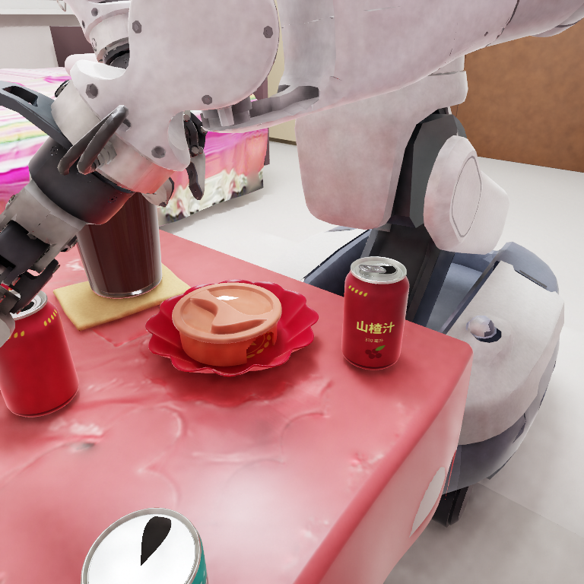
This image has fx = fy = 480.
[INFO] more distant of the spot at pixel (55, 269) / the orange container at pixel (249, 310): the orange container at pixel (249, 310)
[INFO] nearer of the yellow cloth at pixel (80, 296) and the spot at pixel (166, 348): the spot at pixel (166, 348)
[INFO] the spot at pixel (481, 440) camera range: 0.730m
